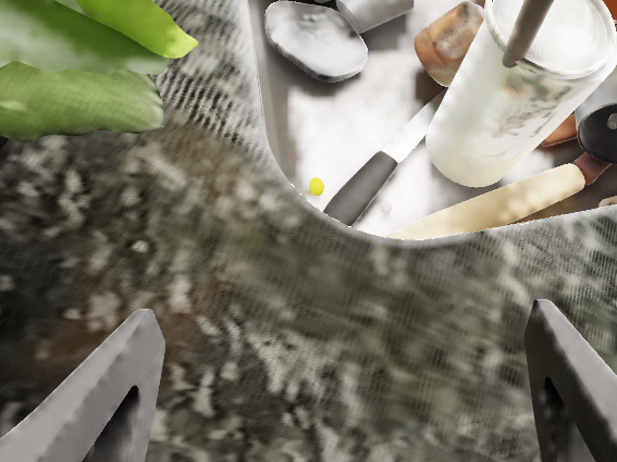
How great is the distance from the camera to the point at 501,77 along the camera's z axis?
0.852 feet

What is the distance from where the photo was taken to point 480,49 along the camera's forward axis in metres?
0.267

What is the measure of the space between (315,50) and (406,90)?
2.86 inches

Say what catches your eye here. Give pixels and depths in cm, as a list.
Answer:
- white cloudy drinking glass (498, 126): 29.1 cm

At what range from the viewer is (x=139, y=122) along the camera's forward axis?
18.2cm

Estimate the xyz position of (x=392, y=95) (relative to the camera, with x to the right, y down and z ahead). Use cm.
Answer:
(6.2, -10.1, 40.2)

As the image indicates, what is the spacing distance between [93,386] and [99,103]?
0.345 ft

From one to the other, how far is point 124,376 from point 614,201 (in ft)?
1.112

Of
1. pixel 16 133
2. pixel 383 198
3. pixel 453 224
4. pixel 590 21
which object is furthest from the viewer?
pixel 383 198

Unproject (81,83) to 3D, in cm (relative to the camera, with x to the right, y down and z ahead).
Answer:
(-7.1, -4.7, 18.2)

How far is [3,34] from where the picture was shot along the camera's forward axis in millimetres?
145

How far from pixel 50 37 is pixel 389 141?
0.268 meters

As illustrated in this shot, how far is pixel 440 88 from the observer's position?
403 mm

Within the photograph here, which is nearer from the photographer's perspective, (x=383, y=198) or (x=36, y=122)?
(x=36, y=122)

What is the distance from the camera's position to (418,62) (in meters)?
0.411

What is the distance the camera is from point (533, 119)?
0.897 feet

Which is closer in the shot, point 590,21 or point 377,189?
point 590,21

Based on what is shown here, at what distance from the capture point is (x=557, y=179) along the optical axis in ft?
1.171
